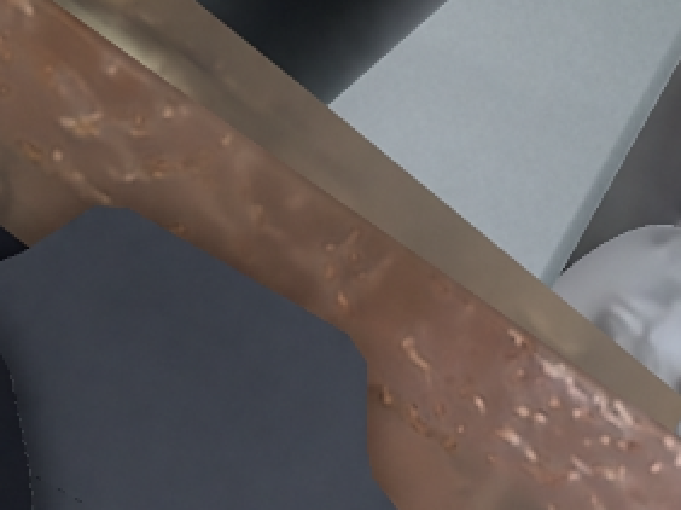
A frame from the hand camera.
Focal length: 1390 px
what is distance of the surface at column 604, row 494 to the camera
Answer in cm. roughly 33.0 centimeters
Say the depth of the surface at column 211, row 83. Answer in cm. roughly 40.4 centimeters
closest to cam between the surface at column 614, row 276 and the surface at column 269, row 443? the surface at column 269, row 443
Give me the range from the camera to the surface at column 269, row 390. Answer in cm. roughly 30.6 centimeters
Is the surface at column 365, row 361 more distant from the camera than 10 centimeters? yes
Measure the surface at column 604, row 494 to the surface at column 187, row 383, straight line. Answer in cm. roughly 10.1 centimeters
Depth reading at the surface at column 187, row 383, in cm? roughly 30.1 centimeters
